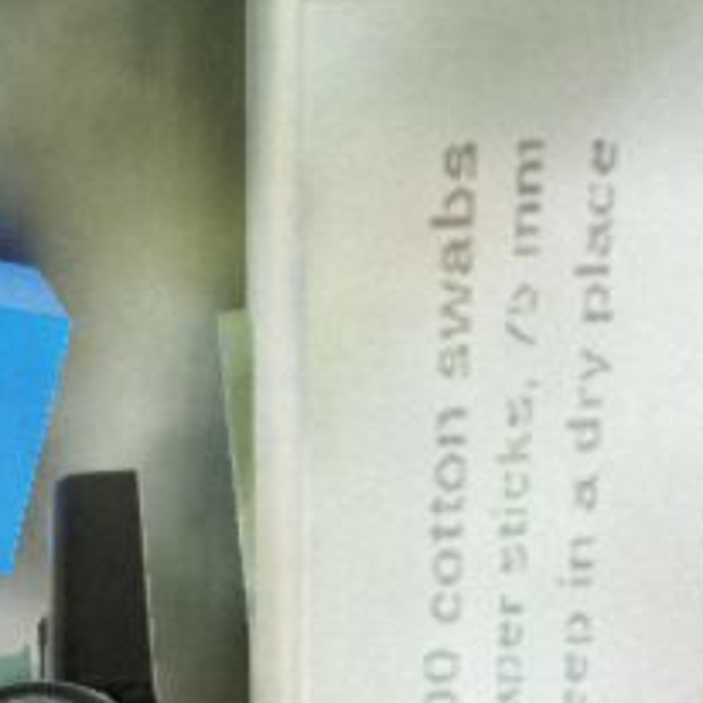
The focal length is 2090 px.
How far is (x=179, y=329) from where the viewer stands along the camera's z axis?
231mm

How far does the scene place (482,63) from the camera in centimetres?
16.9

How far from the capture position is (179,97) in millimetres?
223

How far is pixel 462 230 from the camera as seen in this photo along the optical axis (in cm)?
17.3

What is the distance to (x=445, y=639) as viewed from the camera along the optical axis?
18.4cm

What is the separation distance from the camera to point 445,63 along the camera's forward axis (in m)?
0.168

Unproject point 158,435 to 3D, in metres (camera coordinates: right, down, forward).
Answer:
(-0.022, 0.009, 0.234)

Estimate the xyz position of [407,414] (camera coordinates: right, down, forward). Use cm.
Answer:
(0.5, 0.5, 17.7)

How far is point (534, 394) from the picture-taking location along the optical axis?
0.178m

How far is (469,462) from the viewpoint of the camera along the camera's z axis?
179 millimetres

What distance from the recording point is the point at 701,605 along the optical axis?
0.611 ft

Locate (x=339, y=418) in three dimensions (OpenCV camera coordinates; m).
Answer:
(-0.001, 0.006, 0.176)

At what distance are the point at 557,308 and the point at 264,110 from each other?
41mm

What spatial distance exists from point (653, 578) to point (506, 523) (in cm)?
1.4
